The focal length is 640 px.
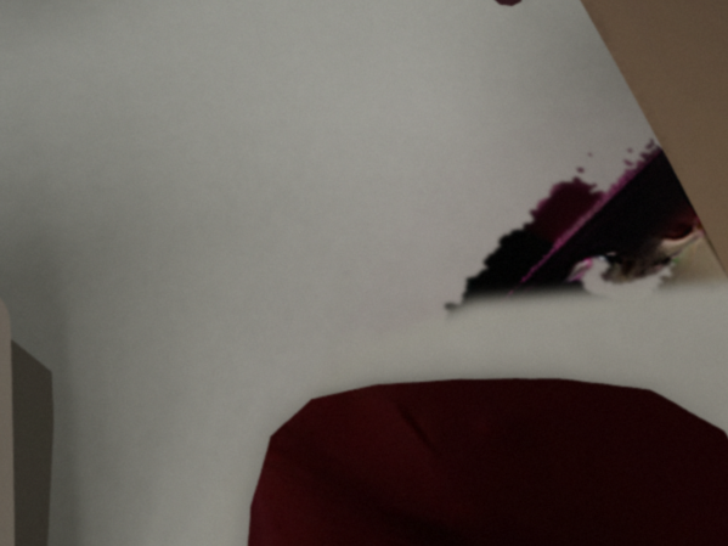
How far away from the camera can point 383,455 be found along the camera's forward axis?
0.740ft

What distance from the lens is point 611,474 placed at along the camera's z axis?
0.721 ft

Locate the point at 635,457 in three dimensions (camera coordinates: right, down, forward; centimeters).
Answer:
(9.8, 6.7, 22.5)

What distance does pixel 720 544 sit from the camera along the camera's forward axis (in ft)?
0.70

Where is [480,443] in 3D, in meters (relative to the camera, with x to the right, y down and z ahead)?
(0.042, 0.061, 0.225)

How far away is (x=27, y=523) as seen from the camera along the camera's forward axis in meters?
0.20

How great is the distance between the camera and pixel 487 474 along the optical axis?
21.7 cm

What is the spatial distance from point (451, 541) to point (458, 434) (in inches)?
1.49

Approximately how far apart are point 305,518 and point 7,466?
0.09 m

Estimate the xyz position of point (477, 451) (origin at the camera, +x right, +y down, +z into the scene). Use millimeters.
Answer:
(40, 64, 223)

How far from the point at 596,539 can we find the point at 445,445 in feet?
0.19

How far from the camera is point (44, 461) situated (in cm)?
22.8

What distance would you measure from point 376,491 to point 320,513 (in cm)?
2.1

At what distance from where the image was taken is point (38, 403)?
23.5 cm

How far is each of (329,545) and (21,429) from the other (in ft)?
0.37

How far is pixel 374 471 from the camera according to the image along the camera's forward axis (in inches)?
8.76

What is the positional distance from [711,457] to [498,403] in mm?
81

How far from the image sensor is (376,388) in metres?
0.24
